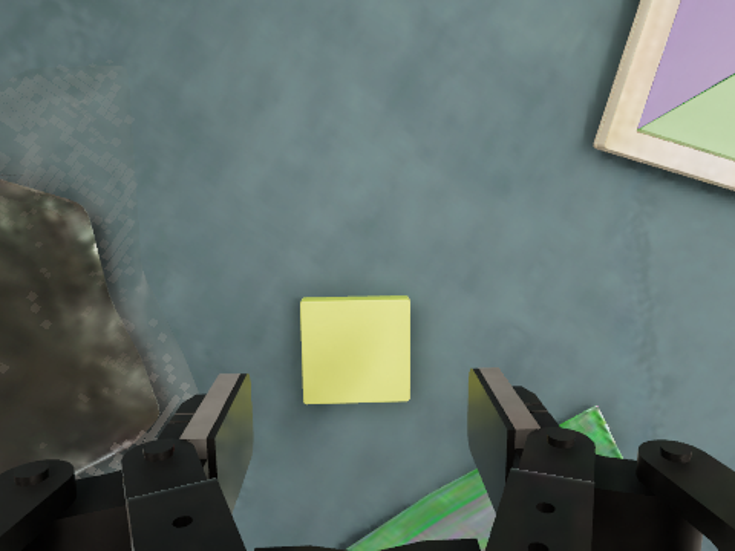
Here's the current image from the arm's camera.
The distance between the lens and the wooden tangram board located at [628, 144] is 18.6 cm.
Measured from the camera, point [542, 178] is 19.6 cm away.
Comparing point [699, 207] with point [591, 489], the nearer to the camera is point [591, 489].
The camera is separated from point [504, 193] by 19.7 cm.
